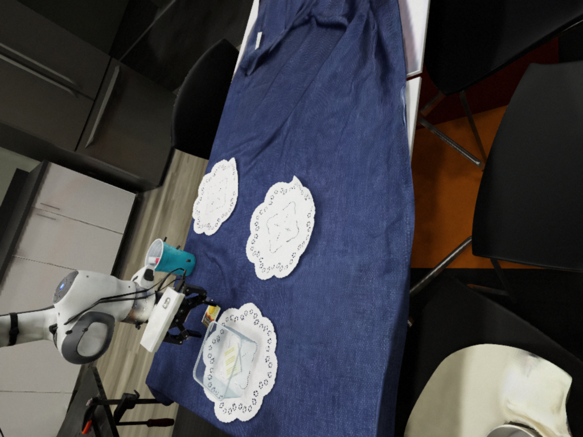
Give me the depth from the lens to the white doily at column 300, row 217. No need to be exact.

0.86 meters.

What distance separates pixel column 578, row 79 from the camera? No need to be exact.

0.80 meters.

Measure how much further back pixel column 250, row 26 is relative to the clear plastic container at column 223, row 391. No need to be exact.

0.61 meters.

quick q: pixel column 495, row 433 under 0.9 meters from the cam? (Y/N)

Y.

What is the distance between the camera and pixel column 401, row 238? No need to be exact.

0.65 meters.

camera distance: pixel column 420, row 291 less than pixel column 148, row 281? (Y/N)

N.

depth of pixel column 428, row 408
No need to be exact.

0.76 meters.

